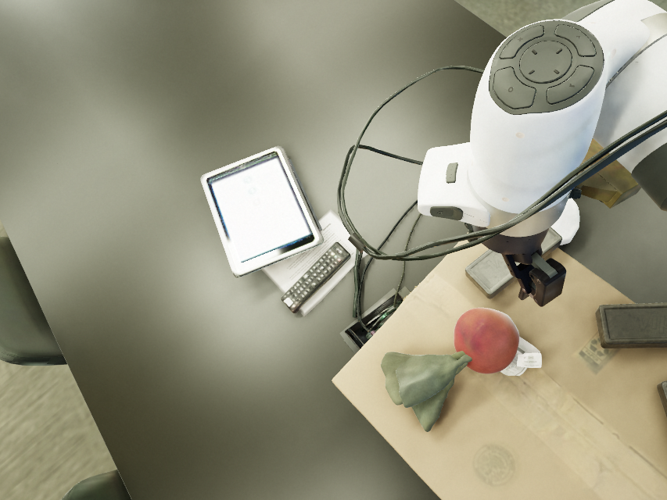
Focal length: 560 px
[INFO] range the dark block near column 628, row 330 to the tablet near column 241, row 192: 804 mm.
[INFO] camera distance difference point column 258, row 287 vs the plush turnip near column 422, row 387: 475 mm.
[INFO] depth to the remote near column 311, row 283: 1144 mm.
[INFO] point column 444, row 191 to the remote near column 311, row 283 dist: 664 mm.
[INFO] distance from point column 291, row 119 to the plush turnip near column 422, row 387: 803 mm.
